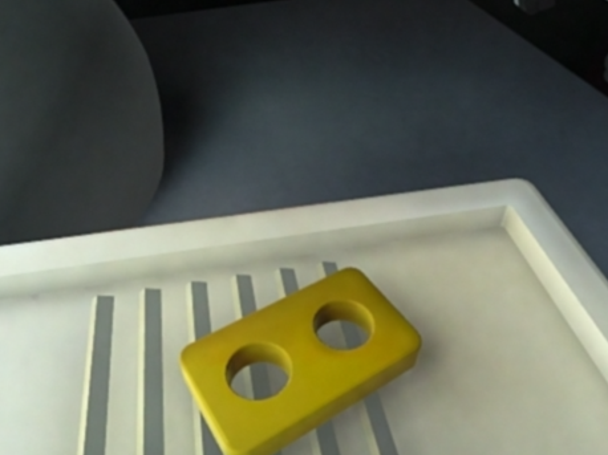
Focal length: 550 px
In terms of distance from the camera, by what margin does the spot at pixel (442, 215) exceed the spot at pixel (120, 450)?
39 mm

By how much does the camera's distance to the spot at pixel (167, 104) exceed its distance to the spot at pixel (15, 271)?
368 mm

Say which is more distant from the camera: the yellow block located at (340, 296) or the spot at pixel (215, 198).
the spot at pixel (215, 198)

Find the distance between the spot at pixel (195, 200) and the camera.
409 mm

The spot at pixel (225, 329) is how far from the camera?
114 mm

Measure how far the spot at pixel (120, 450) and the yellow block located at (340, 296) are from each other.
54 mm

